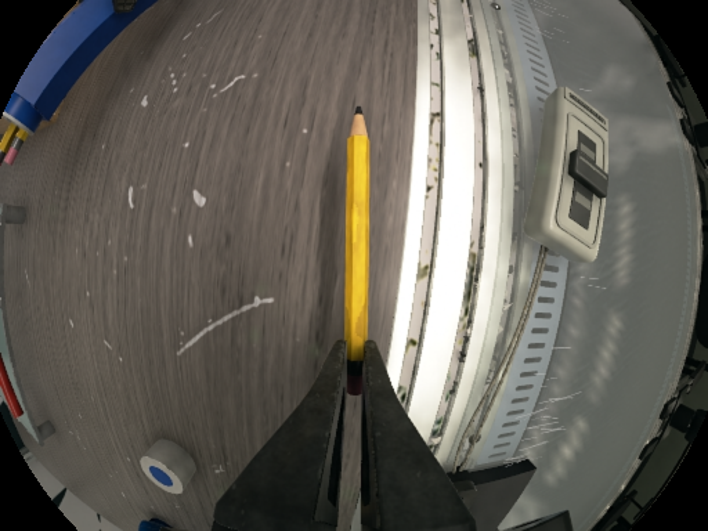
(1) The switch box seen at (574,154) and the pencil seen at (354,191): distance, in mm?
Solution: ~130 millimetres
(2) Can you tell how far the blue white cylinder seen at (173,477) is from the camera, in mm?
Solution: ~113 millimetres
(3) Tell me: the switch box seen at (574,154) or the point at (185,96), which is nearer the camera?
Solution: the switch box seen at (574,154)
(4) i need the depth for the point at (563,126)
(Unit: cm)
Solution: ~10.9 centimetres
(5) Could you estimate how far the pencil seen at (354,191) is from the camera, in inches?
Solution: ~3.7 inches
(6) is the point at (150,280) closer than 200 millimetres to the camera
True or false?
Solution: true
